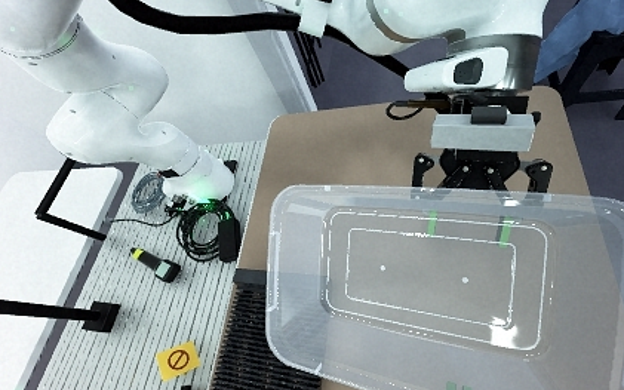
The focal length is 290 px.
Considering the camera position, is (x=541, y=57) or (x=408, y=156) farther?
(x=541, y=57)

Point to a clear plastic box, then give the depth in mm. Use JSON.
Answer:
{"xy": [473, 270], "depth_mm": 335}

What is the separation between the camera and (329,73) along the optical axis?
2.118 metres

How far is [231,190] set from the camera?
0.855 m

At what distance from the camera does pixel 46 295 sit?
2.885 feet

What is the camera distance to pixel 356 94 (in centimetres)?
194.4

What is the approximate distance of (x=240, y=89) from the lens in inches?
61.80

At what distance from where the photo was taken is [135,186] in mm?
991

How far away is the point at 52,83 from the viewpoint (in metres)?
0.457

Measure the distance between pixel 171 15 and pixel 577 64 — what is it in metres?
1.578

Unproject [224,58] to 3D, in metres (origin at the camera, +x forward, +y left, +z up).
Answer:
(1.406, 0.407, 0.642)

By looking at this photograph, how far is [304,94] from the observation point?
5.056ft

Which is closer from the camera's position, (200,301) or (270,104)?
(200,301)

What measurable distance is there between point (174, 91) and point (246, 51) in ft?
1.859

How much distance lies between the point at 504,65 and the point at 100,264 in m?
1.058

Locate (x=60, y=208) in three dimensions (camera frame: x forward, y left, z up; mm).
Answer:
(1052, 878, -48)

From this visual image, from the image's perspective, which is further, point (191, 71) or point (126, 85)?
point (191, 71)

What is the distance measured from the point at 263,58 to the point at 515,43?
126.6 cm
